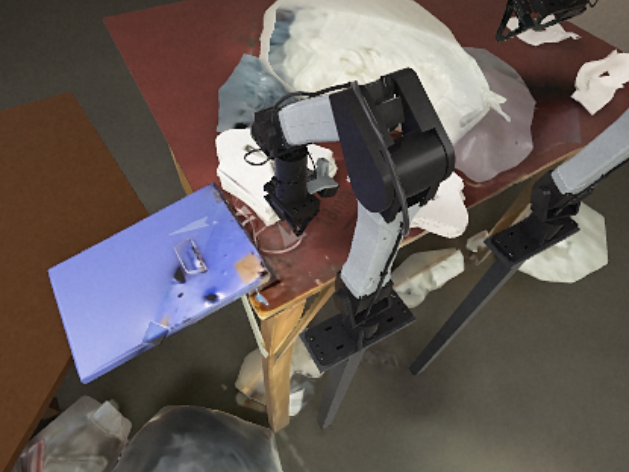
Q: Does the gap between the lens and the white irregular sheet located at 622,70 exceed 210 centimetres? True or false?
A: False.
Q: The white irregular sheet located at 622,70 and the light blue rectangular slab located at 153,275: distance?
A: 142.5 centimetres.
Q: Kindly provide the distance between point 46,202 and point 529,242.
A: 108.0 centimetres.
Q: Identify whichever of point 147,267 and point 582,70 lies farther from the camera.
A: Point 582,70.
